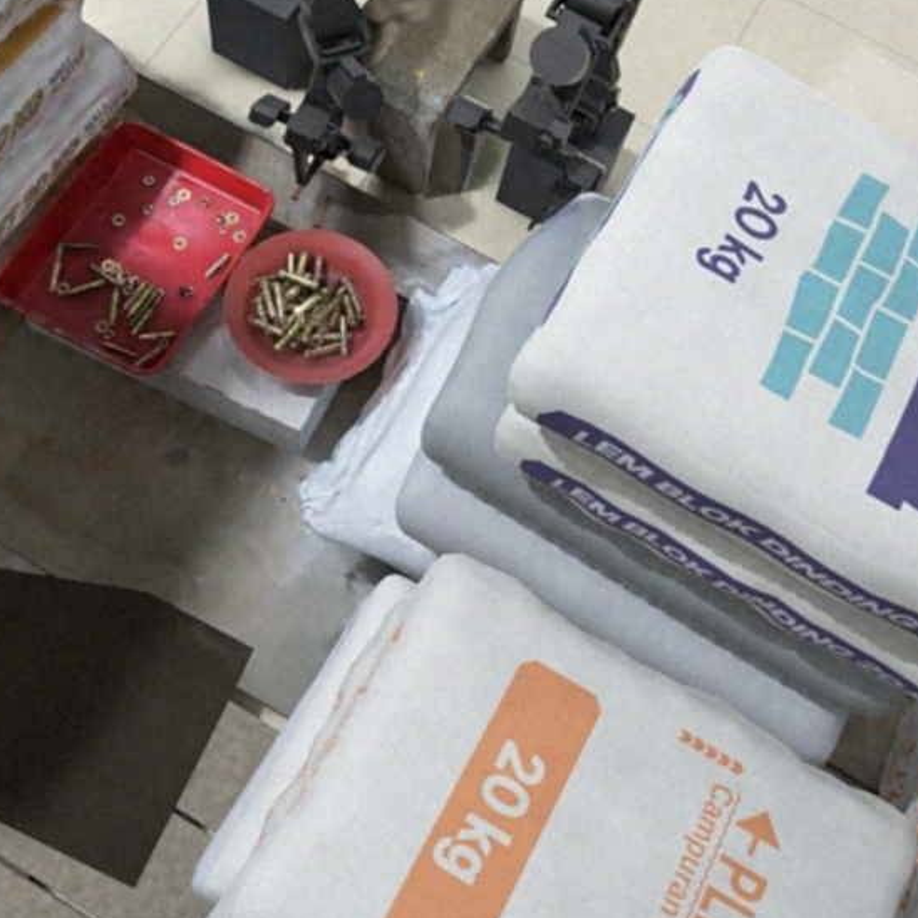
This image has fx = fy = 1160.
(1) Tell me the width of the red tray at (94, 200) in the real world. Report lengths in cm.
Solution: about 25cm
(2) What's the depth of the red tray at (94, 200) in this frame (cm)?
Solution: about 155cm
